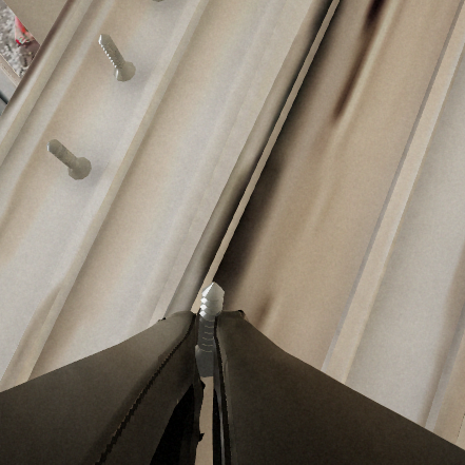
the silver screw at pixel (120, 68) approach depth from fingertips: 8.0 centimeters
fingertip centering move for the silver screw at pixel (120, 68): 3.0 centimeters left, 4.8 centimeters up
